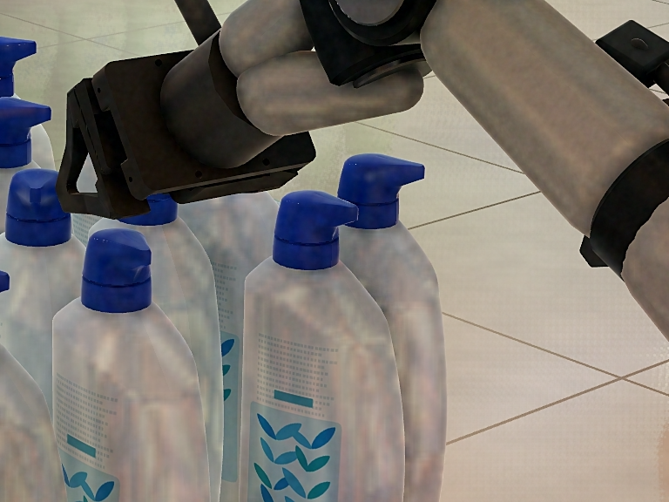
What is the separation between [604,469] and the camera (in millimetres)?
2986

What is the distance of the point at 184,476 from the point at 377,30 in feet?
1.062

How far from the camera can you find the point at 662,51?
163.0 centimetres

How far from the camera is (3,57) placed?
1.645m

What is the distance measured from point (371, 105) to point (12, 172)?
17.59 inches

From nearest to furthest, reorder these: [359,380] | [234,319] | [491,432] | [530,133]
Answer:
[530,133] < [359,380] < [234,319] < [491,432]

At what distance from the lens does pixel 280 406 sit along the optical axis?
4.493ft

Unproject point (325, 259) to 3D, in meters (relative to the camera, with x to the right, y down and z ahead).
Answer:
(-0.005, 0.004, 1.358)

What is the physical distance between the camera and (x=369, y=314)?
1369 mm

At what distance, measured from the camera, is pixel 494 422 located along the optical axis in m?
3.112

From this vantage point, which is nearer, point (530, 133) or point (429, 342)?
point (530, 133)

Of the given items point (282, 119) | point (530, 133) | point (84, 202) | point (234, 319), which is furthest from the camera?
point (234, 319)

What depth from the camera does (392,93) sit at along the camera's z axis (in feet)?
3.644

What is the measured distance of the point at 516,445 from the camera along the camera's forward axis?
3.044m

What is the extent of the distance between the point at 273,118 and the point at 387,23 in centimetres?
9.8

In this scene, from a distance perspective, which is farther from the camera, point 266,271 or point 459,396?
point 459,396

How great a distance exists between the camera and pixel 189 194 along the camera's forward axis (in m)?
1.180

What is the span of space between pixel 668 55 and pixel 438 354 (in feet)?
1.029

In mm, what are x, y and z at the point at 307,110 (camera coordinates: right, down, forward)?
(-12, -63, 1121)

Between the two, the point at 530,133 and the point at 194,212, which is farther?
the point at 194,212

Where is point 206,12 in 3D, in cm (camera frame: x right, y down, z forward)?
(-6.0, -11.2, 117.3)

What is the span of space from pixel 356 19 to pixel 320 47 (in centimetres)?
6.1

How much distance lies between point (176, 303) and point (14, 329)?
9.8 centimetres
